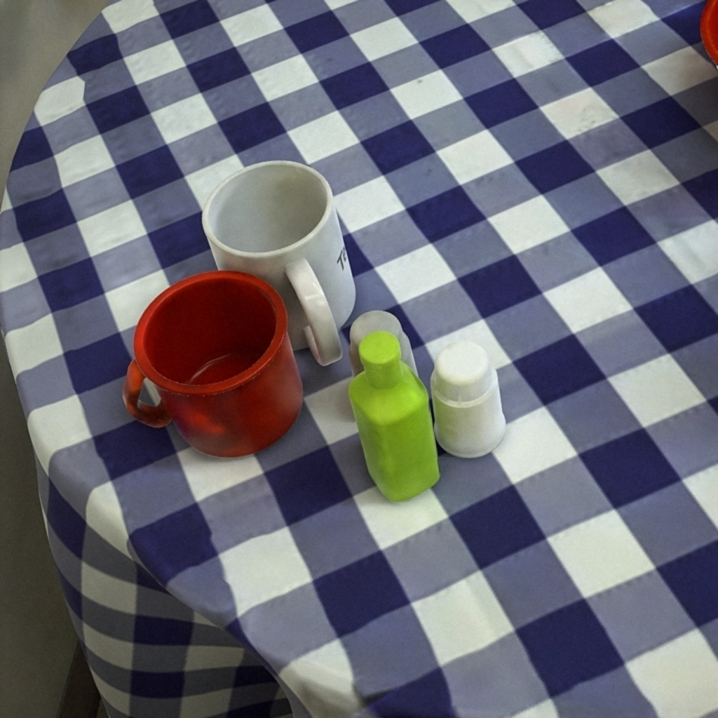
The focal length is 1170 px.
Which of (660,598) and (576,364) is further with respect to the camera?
(576,364)

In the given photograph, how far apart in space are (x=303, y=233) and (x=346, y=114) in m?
0.156

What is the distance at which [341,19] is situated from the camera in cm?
98.3

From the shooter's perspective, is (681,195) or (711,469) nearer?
(711,469)

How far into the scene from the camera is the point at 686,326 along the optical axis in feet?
2.432

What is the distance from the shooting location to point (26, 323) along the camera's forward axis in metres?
0.826

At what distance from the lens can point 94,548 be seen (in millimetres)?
767

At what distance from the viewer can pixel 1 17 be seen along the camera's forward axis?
3.901 feet

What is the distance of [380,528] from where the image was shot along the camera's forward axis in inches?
27.02

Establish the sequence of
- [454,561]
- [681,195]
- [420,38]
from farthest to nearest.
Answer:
[420,38] → [681,195] → [454,561]

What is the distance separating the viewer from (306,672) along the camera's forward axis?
64.3 cm

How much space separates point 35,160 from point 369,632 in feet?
1.624

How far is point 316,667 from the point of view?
641 millimetres

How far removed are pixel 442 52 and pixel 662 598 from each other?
493 mm

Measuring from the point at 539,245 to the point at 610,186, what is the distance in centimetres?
7.3

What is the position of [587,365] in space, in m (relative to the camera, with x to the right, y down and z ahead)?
(0.143, 0.004, 0.734)

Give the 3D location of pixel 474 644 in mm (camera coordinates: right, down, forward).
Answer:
(63, 155, 635)
